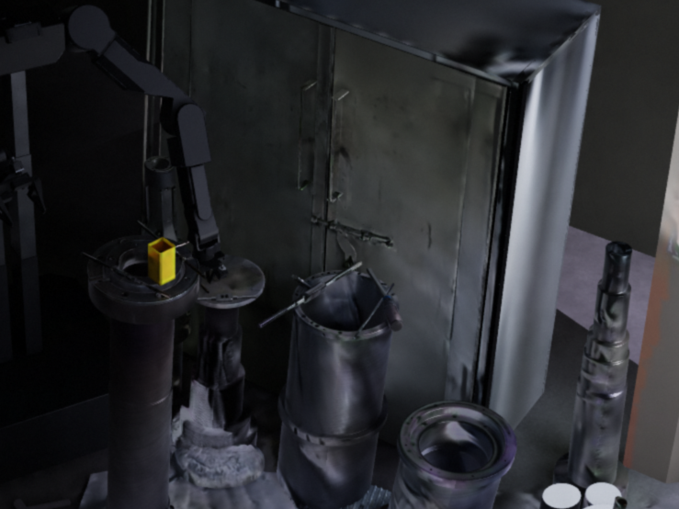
Operator: From the camera, how far is the stepped shaft at pixel (603, 386)?
Robot: 5.06m.
Operator: What's the depth to the whitish rag at pixel (205, 465)?
Robot: 5.27m.
Operator: Looking at this photo, what's the depth of the round-topped pedestal at pixel (209, 405)?
Robot: 5.25m.
